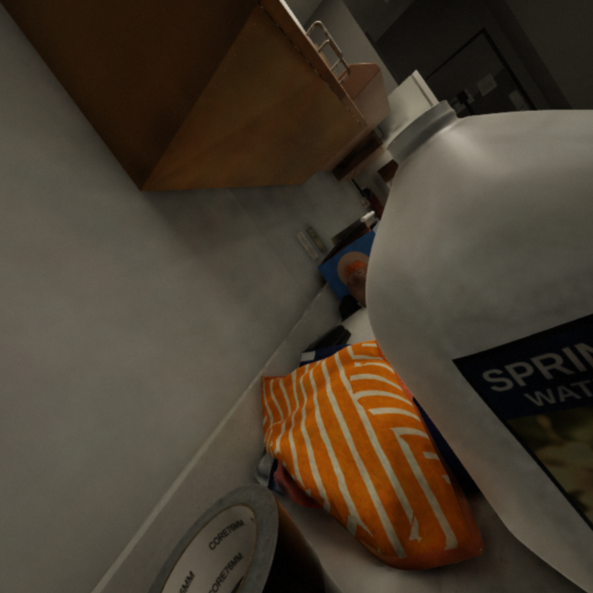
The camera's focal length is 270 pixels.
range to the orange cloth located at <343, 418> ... 27.2 cm
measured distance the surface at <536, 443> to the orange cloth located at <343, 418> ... 17.9 cm
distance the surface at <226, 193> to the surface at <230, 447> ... 59.3 cm
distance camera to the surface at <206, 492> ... 31.7 cm
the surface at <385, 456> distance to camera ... 24.1 cm
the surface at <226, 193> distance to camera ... 69.3 cm
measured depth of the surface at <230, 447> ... 36.6 cm
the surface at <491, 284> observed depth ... 10.1 cm
